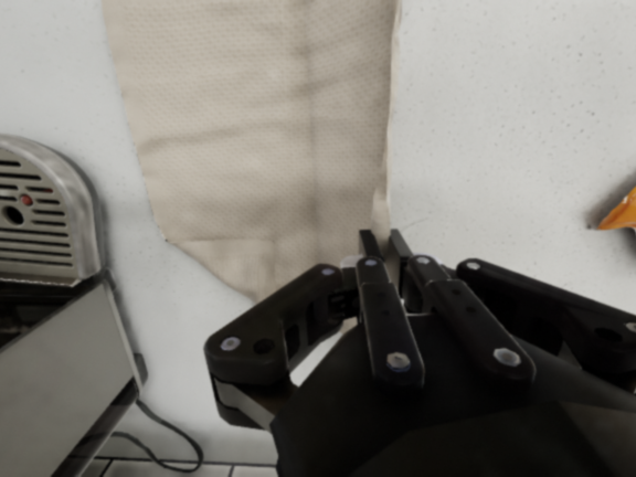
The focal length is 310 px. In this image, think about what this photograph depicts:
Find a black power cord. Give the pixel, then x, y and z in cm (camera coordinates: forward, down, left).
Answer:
(199, 452), at (45.5, 31.4, 17.4)

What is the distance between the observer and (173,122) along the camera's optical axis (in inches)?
11.49

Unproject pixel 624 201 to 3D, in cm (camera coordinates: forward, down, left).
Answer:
(27.0, -3.3, -27.6)

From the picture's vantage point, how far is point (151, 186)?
0.319 meters

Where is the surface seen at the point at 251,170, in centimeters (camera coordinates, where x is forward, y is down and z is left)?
(30.4, -6.7, 6.6)

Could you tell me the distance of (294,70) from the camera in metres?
0.267

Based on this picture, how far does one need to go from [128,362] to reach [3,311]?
13.3cm

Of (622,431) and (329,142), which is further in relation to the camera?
(329,142)

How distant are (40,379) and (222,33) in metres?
0.338

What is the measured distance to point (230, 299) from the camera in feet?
1.220

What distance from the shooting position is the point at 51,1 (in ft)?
0.872

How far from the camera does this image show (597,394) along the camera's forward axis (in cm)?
6.8

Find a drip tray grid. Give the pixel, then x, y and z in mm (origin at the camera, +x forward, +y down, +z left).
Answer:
[1, 218], at (299, -20, 301)

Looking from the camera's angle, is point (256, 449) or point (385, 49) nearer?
point (385, 49)

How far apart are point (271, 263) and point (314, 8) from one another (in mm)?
237

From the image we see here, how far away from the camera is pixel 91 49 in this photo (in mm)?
278

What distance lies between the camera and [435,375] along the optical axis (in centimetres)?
7.4

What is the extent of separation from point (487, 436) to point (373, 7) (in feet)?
0.828

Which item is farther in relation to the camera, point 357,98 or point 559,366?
point 357,98
